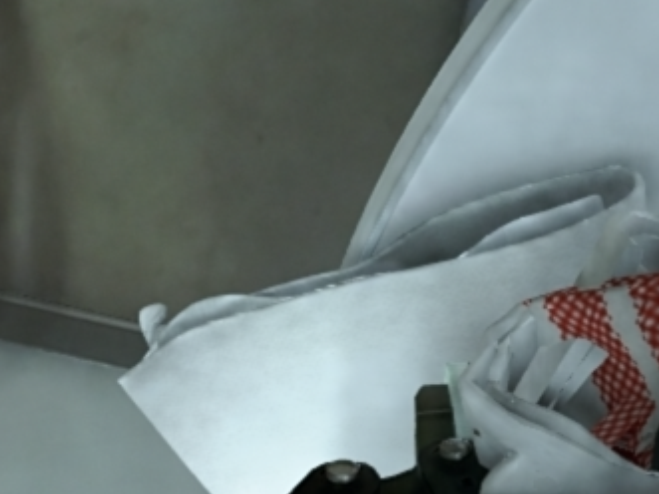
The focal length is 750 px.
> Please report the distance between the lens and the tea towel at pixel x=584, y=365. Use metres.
0.110 metres
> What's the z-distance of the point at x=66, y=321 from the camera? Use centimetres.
114.5 centimetres
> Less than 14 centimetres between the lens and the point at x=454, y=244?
no
